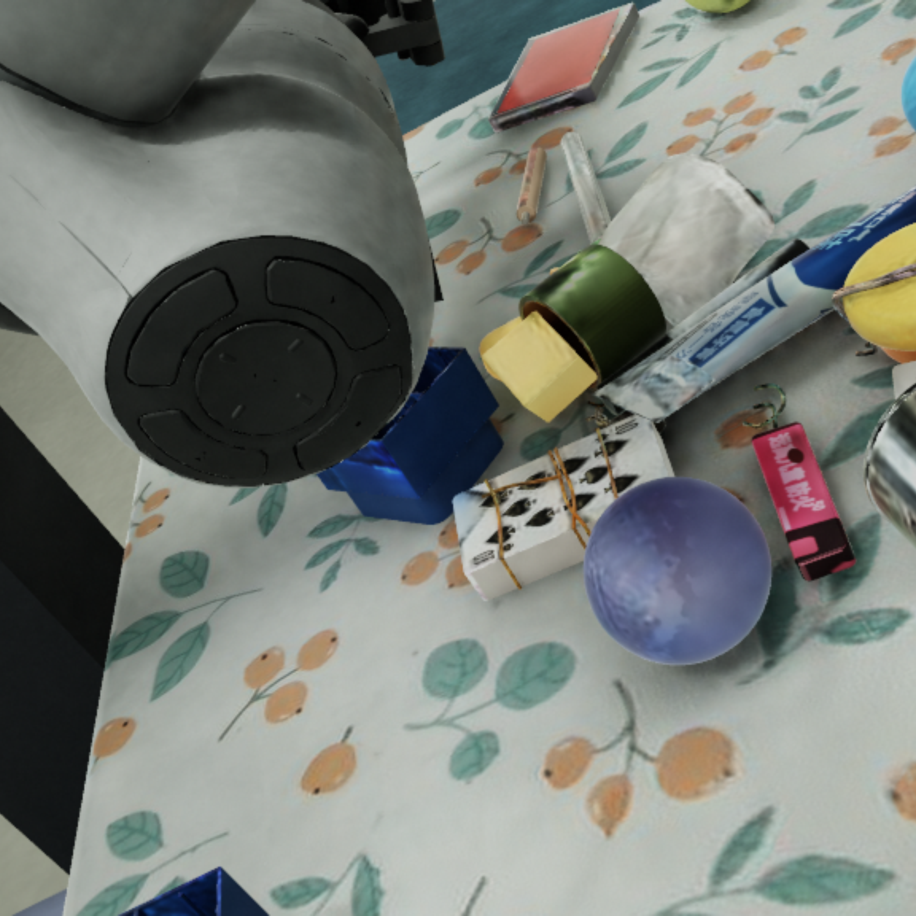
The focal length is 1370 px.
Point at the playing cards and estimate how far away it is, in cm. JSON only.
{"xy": [563, 500], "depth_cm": 56.3}
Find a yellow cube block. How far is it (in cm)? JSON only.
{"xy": [523, 358], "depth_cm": 62.0}
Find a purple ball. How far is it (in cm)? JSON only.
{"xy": [689, 541], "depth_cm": 44.9}
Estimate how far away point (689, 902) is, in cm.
41.3
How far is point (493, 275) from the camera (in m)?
0.785
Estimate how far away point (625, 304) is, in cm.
61.6
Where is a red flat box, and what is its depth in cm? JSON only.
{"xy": [551, 73], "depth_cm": 95.3}
